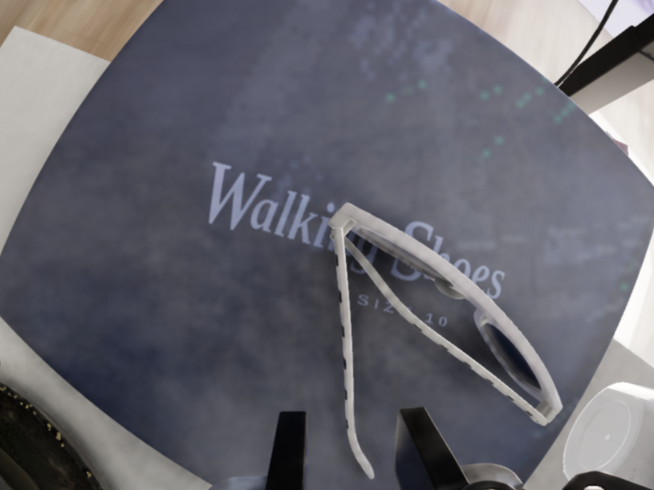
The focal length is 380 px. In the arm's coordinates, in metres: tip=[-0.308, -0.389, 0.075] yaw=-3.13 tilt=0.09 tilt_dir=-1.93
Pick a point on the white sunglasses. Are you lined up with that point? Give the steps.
White sunglasses: pixel (492, 328)
Where the gripper would land: (332, 374)
Gap right in the picture ≈ 0.064 m
Gap up in the picture ≈ 0.020 m
Picture right, in the arm's axes = (cos(yaw), sin(yaw)) = (cos(-3.13), sin(-3.13)) = (-1.000, -0.012)
Picture up, in the arm's axes = (-sin(yaw), cos(yaw)) = (0.012, -1.000)
Move = gap right × picture right + gap up × picture up = 0.064 × (-1.000, -0.012) + 0.020 × (0.012, -1.000) = (-0.064, -0.021) m
Goal = tip + move = (-0.308, -0.389) + (-0.064, -0.021) = (-0.372, -0.410) m
Length of the move = √((-0.064)² + (-0.021)²) = 0.067 m
Lined up (within 0.02 m)? 0.067 ≥ 0.02, so no
